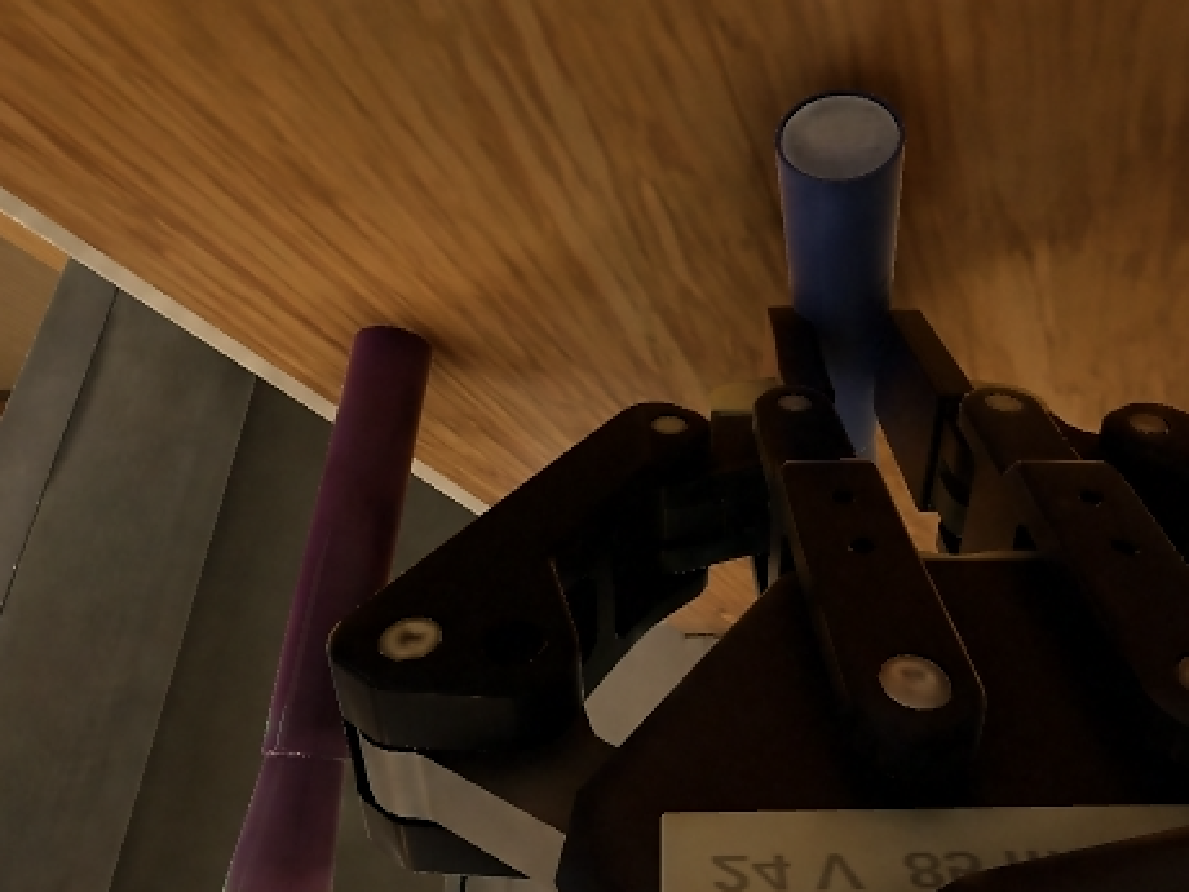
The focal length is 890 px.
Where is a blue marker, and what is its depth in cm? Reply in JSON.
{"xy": [851, 231], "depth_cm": 13.3}
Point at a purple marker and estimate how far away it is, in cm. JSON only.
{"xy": [383, 376], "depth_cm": 19.9}
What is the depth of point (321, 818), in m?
0.16
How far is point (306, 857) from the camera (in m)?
0.16
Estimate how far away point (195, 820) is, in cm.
37.0
